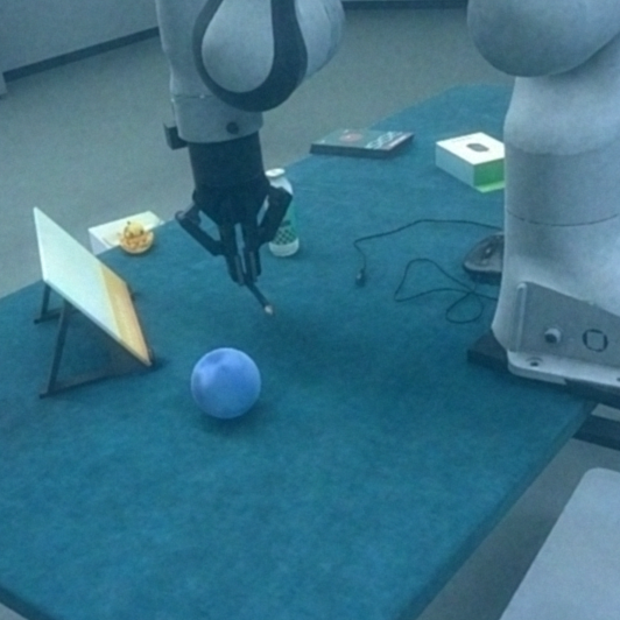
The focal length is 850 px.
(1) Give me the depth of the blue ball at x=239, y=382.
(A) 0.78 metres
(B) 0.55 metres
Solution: A
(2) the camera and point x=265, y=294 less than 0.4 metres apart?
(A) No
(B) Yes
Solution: A
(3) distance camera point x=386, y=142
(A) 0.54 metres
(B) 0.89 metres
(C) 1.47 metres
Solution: C
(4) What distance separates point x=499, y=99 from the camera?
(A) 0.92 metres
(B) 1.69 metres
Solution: B
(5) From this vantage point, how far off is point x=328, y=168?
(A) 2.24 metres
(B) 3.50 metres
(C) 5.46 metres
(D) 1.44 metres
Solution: D
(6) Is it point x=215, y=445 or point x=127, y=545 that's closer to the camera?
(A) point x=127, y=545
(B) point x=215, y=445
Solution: A
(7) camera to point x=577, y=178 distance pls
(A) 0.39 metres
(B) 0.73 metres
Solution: B
